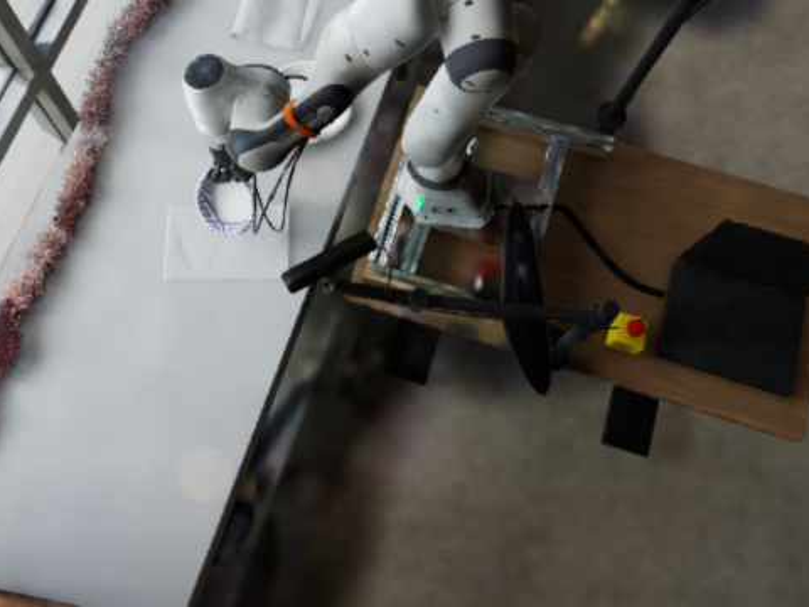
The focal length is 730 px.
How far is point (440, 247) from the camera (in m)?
1.712
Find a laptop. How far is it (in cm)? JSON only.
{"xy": [752, 317], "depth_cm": 164.2}
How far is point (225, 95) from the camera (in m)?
1.205
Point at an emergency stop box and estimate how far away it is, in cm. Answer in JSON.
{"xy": [627, 331], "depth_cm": 157.7}
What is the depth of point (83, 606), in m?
1.421
